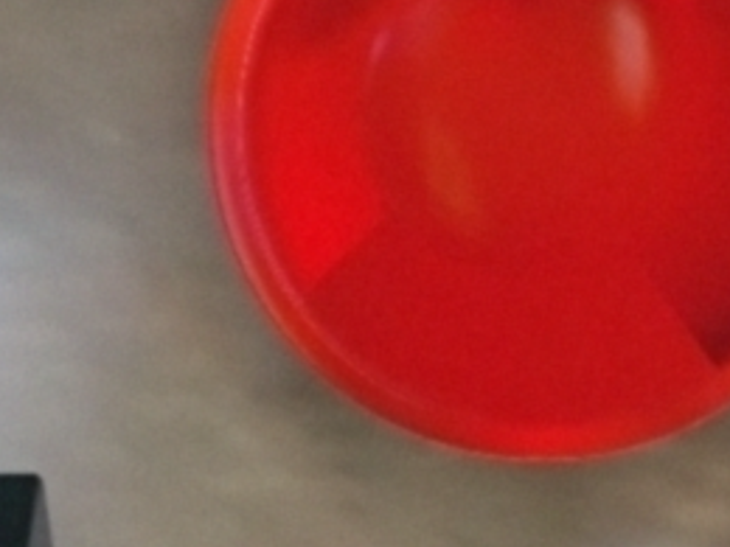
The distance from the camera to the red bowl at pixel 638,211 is 14.4 cm.
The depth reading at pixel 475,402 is 12.9 cm.
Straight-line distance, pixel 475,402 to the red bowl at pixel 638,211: 2.5 cm.
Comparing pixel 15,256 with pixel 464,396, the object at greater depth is pixel 15,256.
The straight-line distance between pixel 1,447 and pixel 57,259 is 1.7 cm.
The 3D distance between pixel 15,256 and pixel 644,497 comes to 5.8 cm.
